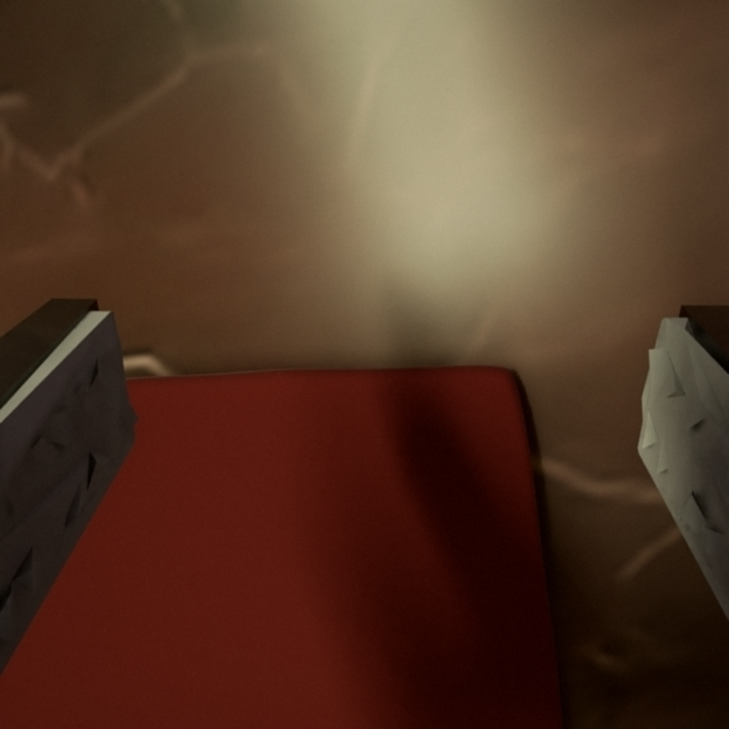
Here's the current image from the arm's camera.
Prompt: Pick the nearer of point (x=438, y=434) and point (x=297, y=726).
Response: point (x=438, y=434)

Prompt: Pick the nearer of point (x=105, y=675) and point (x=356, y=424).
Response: point (x=356, y=424)

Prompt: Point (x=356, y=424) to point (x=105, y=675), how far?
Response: 92 mm

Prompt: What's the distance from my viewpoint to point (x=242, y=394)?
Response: 149 mm

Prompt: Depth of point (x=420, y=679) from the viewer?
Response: 151 mm

